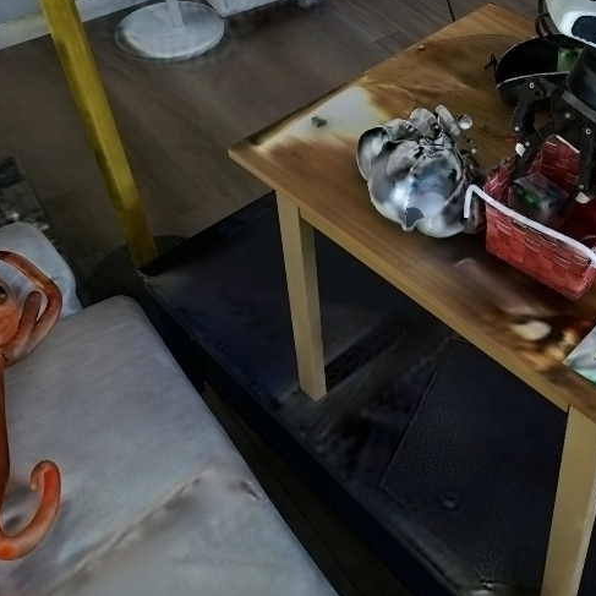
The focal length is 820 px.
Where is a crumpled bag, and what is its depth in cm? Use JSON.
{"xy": [413, 158], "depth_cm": 88.4}
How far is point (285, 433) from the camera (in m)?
1.653
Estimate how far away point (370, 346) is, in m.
1.483
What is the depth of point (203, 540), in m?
1.224
